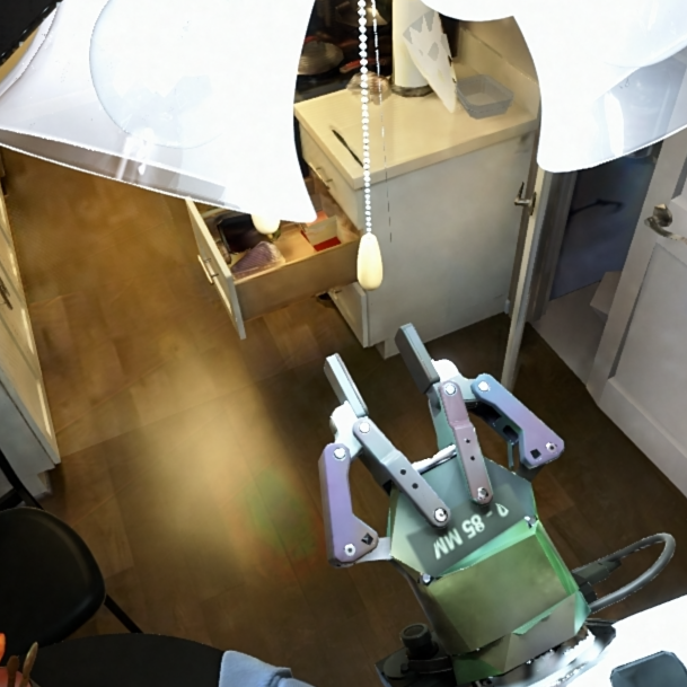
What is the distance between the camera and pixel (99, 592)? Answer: Looks like 1.75 meters.
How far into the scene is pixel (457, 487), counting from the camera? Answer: Roughly 0.37 meters.
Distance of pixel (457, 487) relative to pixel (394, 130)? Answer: It's about 1.99 meters.
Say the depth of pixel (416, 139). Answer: That's 2.18 meters.
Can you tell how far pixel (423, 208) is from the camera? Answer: 2.29 meters from the camera.
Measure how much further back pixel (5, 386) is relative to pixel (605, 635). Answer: Estimated 1.72 meters.
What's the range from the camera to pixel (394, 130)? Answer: About 2.21 meters.
